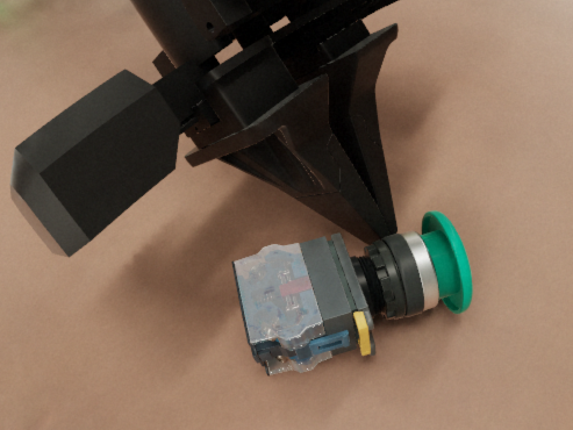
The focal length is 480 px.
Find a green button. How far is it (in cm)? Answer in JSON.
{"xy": [301, 323], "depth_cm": 14.7}
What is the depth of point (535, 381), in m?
0.161
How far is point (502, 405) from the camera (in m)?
0.157
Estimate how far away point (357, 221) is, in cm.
17.4
